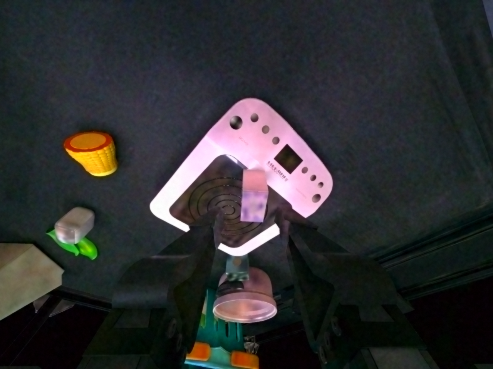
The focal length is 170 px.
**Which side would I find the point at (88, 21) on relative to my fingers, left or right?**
Left

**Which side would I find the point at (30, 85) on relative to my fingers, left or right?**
Left

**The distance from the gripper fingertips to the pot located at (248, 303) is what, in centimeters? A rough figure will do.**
33 centimeters

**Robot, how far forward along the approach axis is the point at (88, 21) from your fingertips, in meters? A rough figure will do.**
0.06 meters

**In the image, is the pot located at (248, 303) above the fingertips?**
No

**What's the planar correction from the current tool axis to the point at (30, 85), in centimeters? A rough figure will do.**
21 centimeters left, then 9 centimeters up

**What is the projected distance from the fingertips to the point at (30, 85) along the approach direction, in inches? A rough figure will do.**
3 inches

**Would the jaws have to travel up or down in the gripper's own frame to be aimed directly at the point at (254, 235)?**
Down

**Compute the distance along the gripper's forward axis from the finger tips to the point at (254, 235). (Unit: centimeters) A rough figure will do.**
7 centimeters

